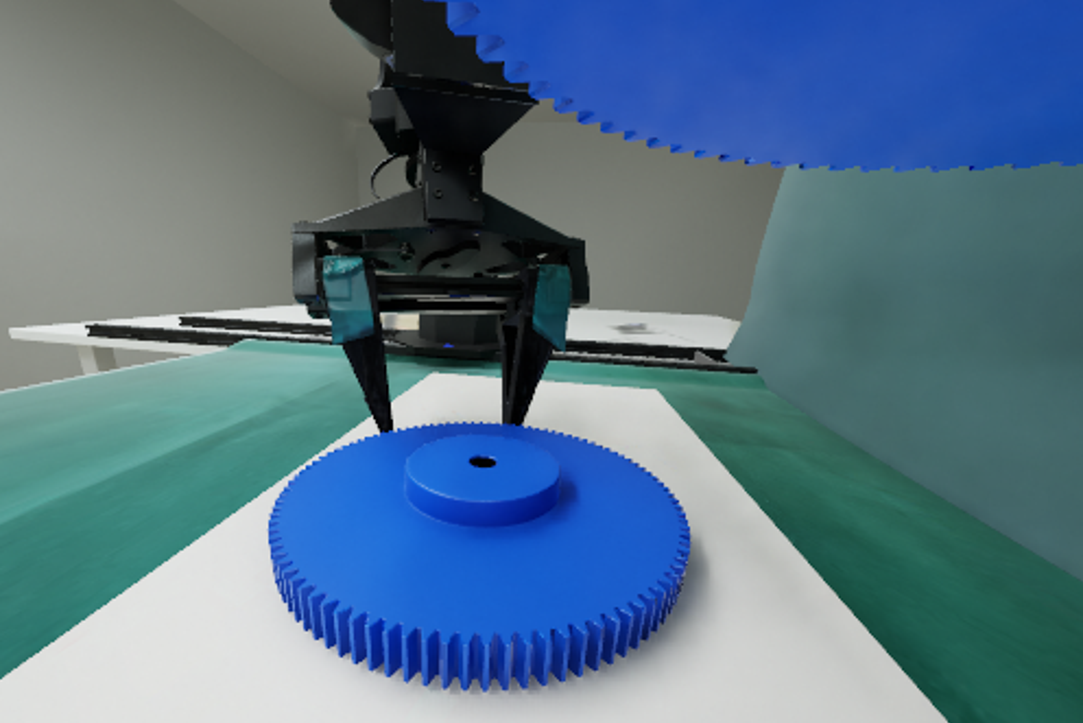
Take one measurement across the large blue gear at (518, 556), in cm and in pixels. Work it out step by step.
Actual size: about 12.2 cm
Edge pixels: (271, 556), (687, 556)
Size in pixels = 687 - 271 = 416 px
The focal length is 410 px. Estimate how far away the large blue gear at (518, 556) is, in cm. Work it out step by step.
Depth = focal length * actual size / size in pixels = 410 * 12.2 / 416 = 12.0 cm
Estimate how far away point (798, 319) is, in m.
0.467
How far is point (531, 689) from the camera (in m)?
0.097
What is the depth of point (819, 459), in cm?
28.0
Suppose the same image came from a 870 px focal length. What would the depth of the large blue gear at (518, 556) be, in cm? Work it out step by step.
Depth = focal length * actual size / size in pixels = 870 * 12.2 / 416 = 25.5 cm
